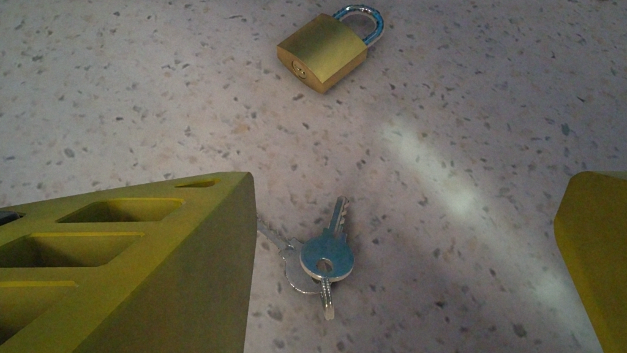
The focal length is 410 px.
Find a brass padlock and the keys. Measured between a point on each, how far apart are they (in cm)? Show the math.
Brass padlock: pixel (319, 56), depth: about 14.6 cm
Keys: pixel (327, 247), depth: about 11.6 cm
Offset in the image plane: about 6.3 cm
Depth offset = 14.6 - 11.6 = 3.0 cm
Straight-line distance = sqrt(offset in the image plane^2 + depth offset^2) = sqrt(6.3^2 + 3.0^2) = 7.0 cm
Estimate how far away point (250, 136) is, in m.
0.145
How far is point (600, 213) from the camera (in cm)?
6.4
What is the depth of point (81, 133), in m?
0.145
